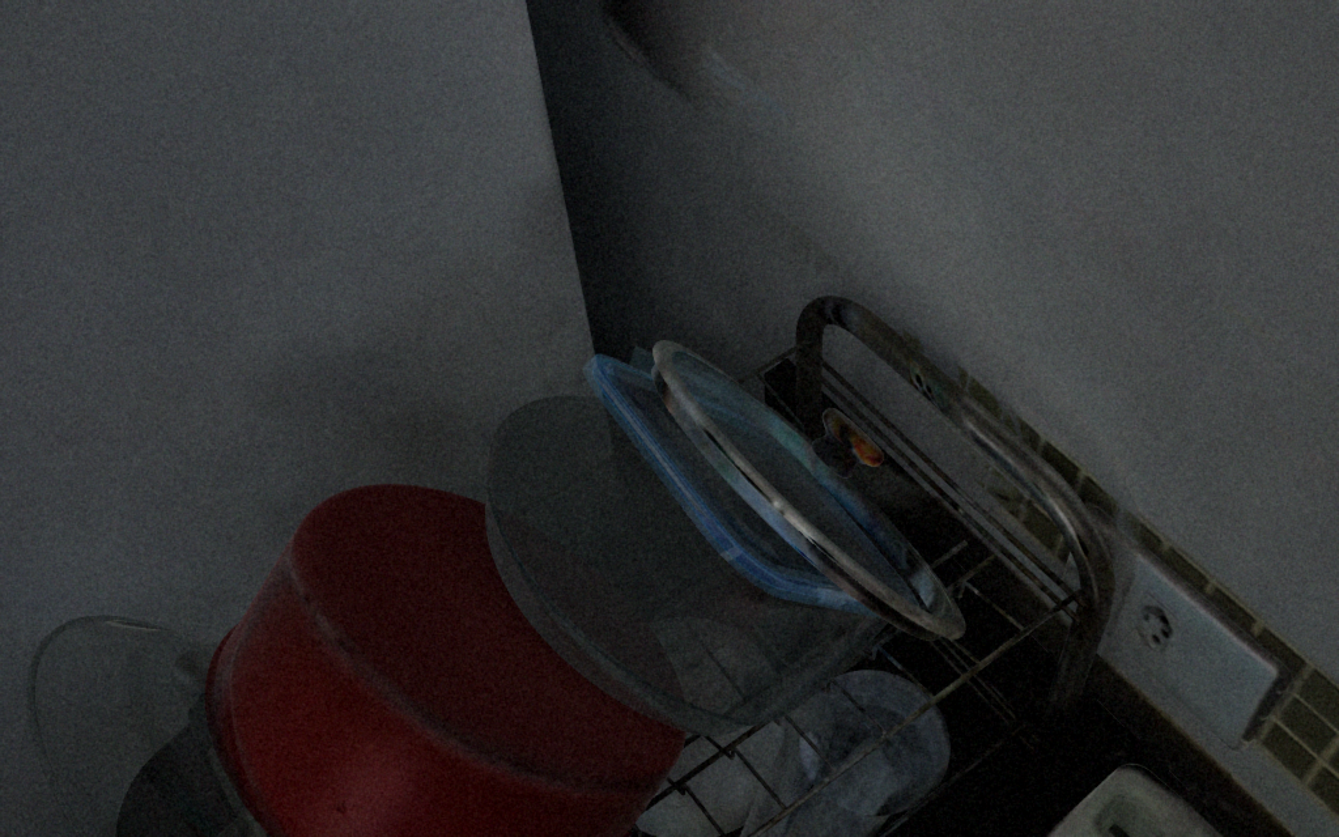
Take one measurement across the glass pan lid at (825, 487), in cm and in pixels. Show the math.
Actual size ≈ 19.8 cm
Edges: (684, 346), (966, 628)
Size in the image = √((966 − 684)² + (628 − 346)²) = 399 px
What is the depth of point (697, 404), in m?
0.533
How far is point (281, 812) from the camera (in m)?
0.457
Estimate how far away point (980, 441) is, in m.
0.605
